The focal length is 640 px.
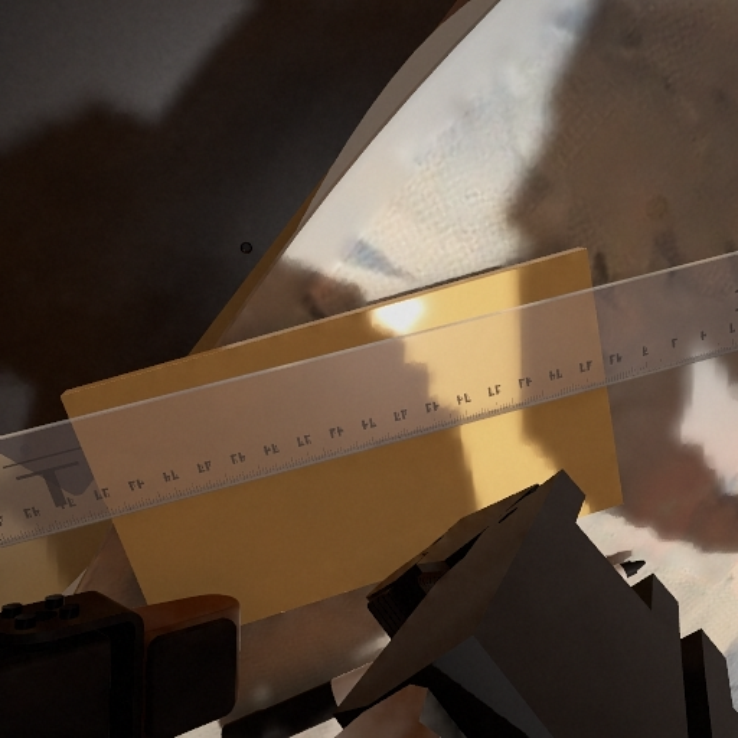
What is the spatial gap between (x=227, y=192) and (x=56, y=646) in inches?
17.36

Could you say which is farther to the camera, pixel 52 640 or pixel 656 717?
pixel 52 640

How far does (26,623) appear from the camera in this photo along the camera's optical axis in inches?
4.86

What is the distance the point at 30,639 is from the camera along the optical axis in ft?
0.399

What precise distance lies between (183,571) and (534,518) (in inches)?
5.27

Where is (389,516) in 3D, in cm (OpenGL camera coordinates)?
(0.6, -4.4, -18.8)

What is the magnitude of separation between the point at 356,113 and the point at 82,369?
1.018 ft

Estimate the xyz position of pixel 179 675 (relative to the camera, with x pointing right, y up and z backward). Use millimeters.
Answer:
(-41, -67, -139)

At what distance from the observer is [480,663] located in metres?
0.050

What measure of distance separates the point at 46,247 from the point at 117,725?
452 mm

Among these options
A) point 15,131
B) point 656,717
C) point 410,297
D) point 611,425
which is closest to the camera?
point 656,717

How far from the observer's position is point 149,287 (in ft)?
1.725

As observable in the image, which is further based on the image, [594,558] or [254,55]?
[254,55]

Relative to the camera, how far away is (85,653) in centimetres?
12.7

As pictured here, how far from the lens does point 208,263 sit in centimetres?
52.8

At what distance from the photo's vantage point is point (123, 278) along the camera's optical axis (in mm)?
521

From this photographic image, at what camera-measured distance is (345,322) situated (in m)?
0.170

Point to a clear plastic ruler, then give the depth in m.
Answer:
(144, 448), 0.169 m
